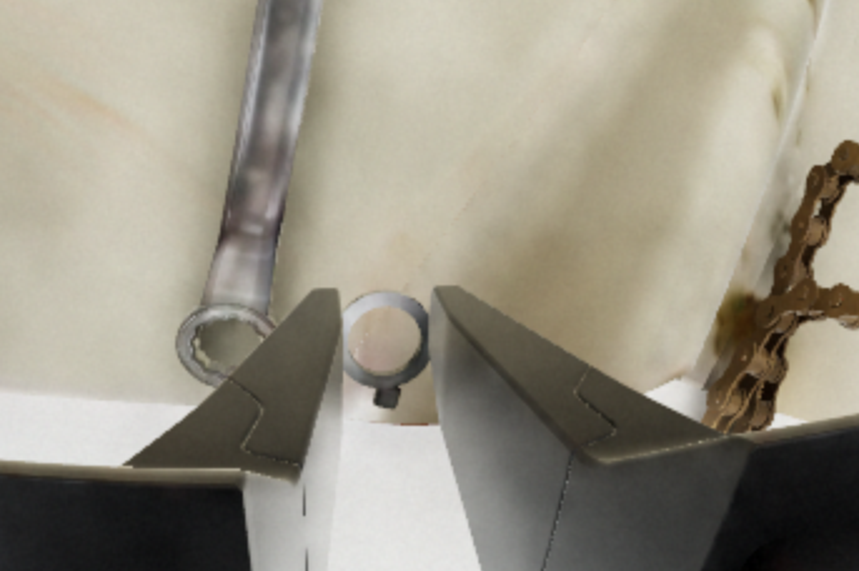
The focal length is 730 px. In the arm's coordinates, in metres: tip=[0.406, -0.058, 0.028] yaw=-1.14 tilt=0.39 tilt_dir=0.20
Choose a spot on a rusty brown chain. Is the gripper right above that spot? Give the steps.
Rusty brown chain: pixel (722, 406)
Going straight down, the gripper lands at: (336, 286)
Offset right in the picture ~ 0.095 m
Offset up in the picture ~ -0.034 m
Picture right, in the arm's axes = (cos(yaw), sin(yaw)) = (cos(-1.14), sin(-1.14)) = (0.418, -0.909)
Picture up, in the arm's axes = (-sin(yaw), cos(yaw)) = (0.909, 0.418)
Move = offset right * picture right + offset up * picture up = 0.095 * (0.418, -0.909) + (-0.034) * (0.909, 0.418) = (0.009, -0.101) m
Target = tip + move = (0.406, -0.058) + (0.009, -0.101) = (0.415, -0.159) m
Length of the move = sqrt(0.009**2 + (-0.101)**2) = 0.101 m
Lined up (within 0.02 m)? 0.101 >= 0.02, so no
